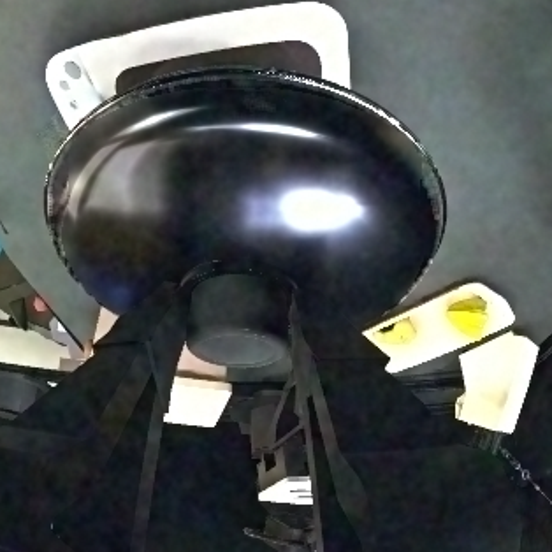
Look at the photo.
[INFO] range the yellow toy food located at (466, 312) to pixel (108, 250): 43cm
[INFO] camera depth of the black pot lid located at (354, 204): 9cm
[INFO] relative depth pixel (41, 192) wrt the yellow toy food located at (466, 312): -13cm
